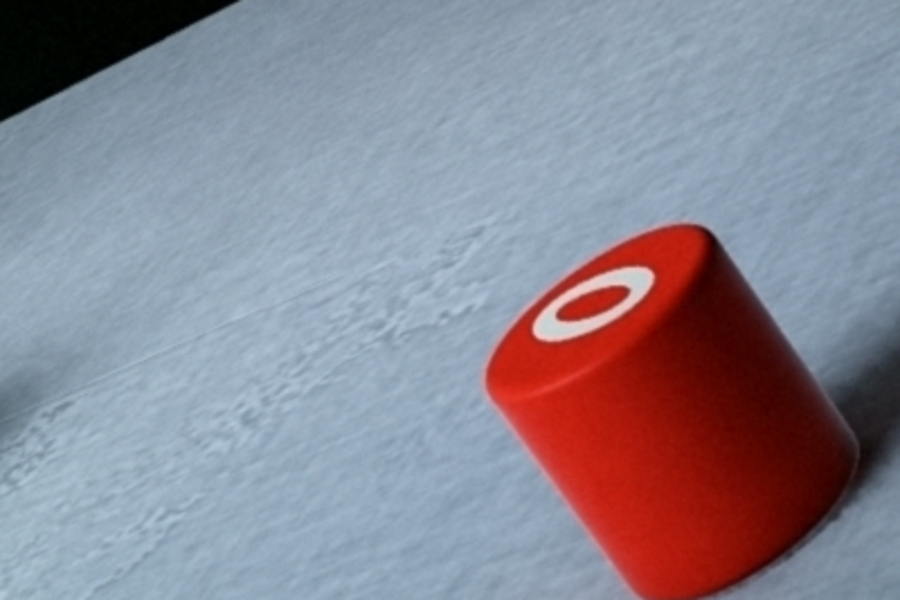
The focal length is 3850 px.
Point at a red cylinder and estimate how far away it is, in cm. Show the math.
Position in the image: (732, 416)
Endpoints: (571, 272), (774, 561)
Size in the image = sqrt((774 - 571)^2 + (561 - 272)^2) = 353 px
Actual size: about 3.8 cm
Distance = focal length * actual size / size in the image = 3850 * 3.8 / 353 = 41.4 cm
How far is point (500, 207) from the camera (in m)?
0.542
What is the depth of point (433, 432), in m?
0.483
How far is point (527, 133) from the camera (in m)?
0.564
